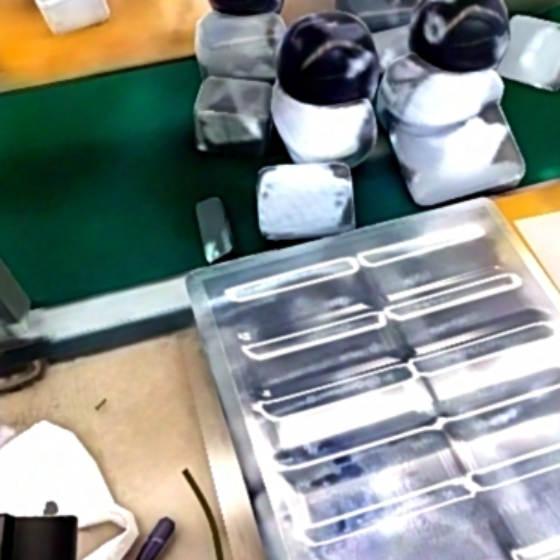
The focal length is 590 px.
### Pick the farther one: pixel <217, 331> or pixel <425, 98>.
Pixel <425, 98>.

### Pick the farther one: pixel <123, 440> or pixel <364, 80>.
Pixel <364, 80>.

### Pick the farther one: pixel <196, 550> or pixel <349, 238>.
Pixel <349, 238>.

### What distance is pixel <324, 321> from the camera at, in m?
About 0.562 metres.

